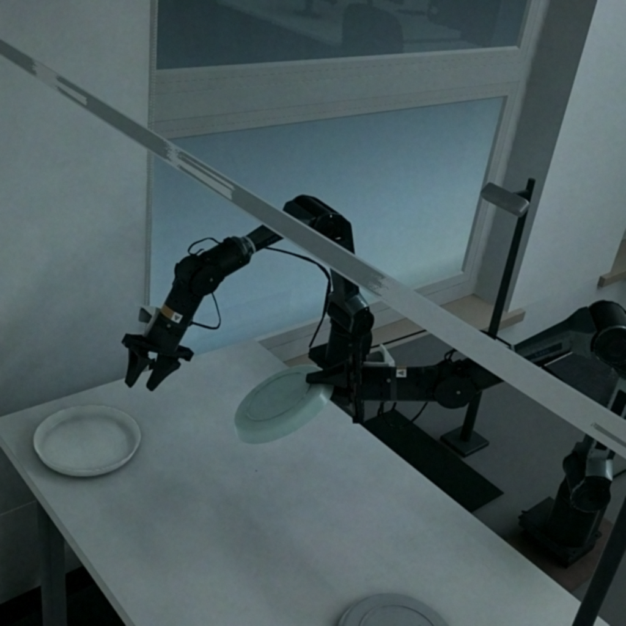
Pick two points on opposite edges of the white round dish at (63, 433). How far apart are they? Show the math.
True size: about 18.5 cm
Edges: (33, 440), (139, 440)
Size in pixels = 139 - 33 = 106 px
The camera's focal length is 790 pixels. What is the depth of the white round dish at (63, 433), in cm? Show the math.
Depth = focal length * true size / size in pixels = 790 * 18.5 / 106 = 137.9 cm
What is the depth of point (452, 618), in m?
1.210
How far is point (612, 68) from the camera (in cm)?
258.5
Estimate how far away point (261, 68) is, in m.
1.873
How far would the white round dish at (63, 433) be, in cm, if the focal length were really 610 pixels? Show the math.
Depth = focal length * true size / size in pixels = 610 * 18.5 / 106 = 106.5 cm
